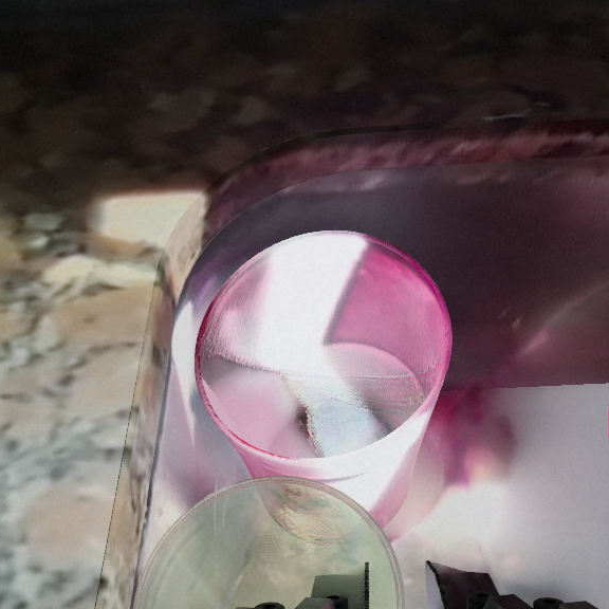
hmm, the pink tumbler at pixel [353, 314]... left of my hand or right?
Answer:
Left.
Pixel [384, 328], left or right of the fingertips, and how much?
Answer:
Left: 0.2 centimetres.
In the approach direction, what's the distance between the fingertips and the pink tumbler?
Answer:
About 7.9 centimetres.
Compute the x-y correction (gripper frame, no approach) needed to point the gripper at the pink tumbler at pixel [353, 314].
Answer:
Left: 1.4 centimetres / up: 7.4 centimetres.
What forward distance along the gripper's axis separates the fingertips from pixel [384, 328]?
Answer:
About 7.5 centimetres.
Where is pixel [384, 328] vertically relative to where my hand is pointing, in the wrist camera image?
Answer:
Up: 6.9 centimetres.
